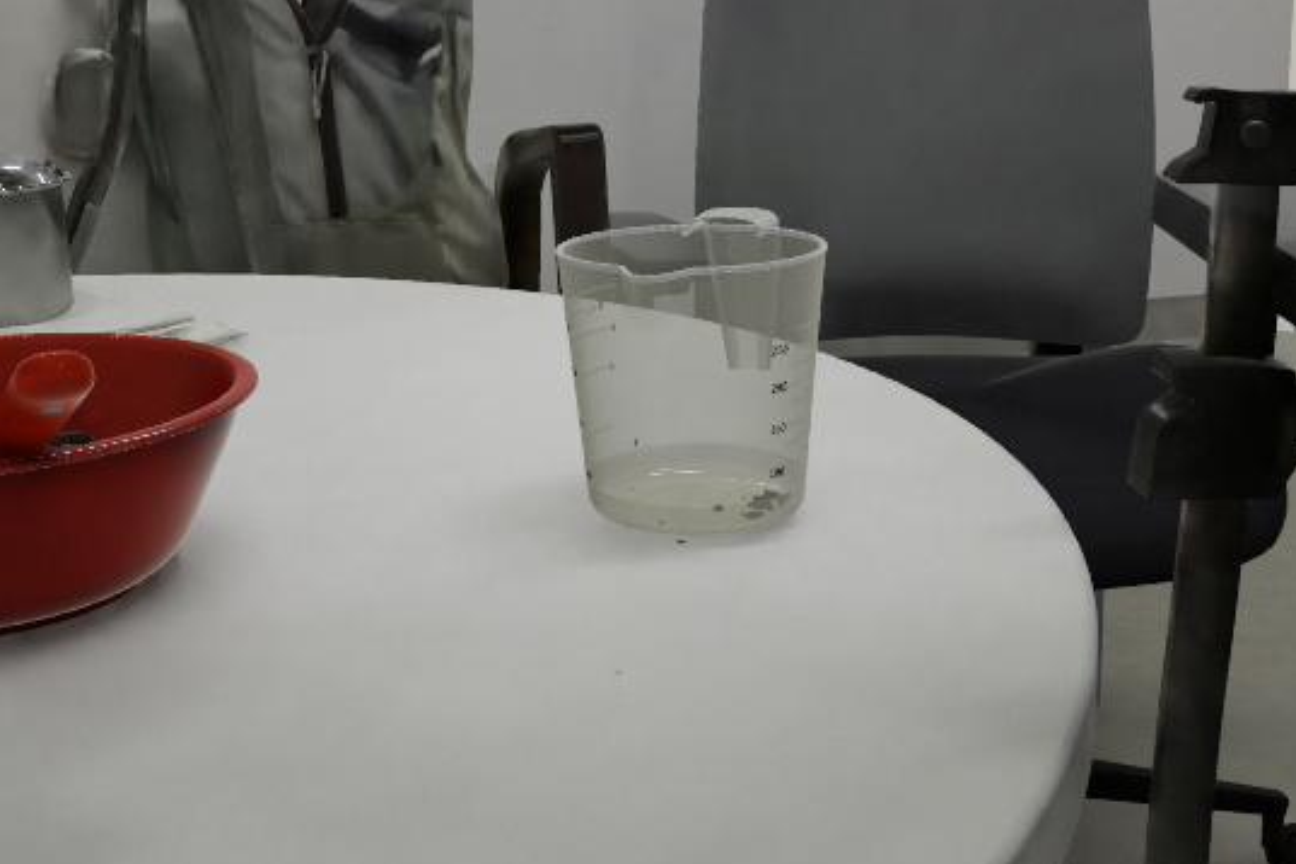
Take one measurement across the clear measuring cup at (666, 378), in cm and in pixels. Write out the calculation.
Real span ≈ 7.3 cm
Opposite edges: (574, 391), (815, 359)
Apparent span = sqrt((815 - 574)^2 + (391 - 359)^2) = 243 px
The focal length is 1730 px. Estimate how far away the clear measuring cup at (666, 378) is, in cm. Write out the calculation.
Depth = focal length * real span / apparent span = 1730 * 7.3 / 243 = 52.0 cm
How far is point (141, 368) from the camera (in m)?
0.558
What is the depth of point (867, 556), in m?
0.506
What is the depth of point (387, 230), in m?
1.298
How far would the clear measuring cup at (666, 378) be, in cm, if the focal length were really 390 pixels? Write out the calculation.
Depth = focal length * real span / apparent span = 390 * 7.3 / 243 = 11.7 cm
